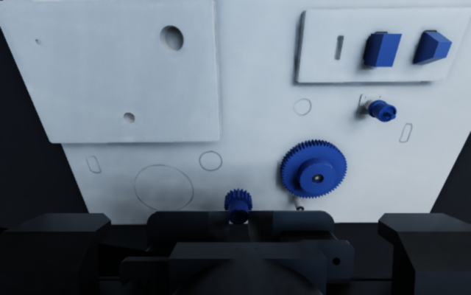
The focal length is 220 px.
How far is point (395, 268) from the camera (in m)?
0.081
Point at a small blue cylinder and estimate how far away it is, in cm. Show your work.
Location: (382, 108)
Endpoints: (369, 104), (395, 117)
Span in the image = √((395 − 369)² + (117 − 104)²) = 29 px
True span ≈ 2.2 cm
Distance from the camera = focal length × true span / span in the image = 220 × 2.2 / 29 = 16.7 cm
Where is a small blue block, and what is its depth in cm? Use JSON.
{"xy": [428, 49], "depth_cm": 15.8}
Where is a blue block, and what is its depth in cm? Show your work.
Location: (382, 53)
Endpoints: (368, 45), (396, 52)
Span in the image = √((396 − 368)² + (52 − 45)²) = 29 px
True span ≈ 2.0 cm
Distance from the camera = focal length × true span / span in the image = 220 × 2.0 / 29 = 15.2 cm
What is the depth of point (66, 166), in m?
0.231
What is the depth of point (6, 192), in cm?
24.6
